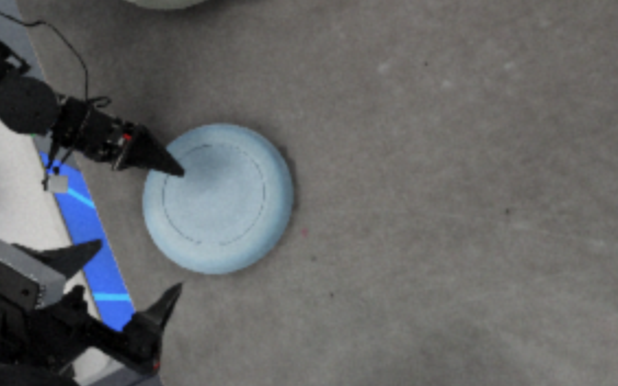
[request] How distant is the blue plate at 220,191 from the spot at 378,16? Answer in a sentence.
[reply] I'd say 31.5 cm.
[request] How far off is the blue plate at 220,191 from whoever took this picture? Answer in a sentence.
[reply] The depth is 92.6 cm.
[request] Is distance camera to the spot at 478,286 smaller than 37 cm? Write 1 for yes and 0 for no.
[reply] 0
[request] Estimate depth: the spot at 215,209. Tell me briefly.
[reply] Depth: 92.3 cm.
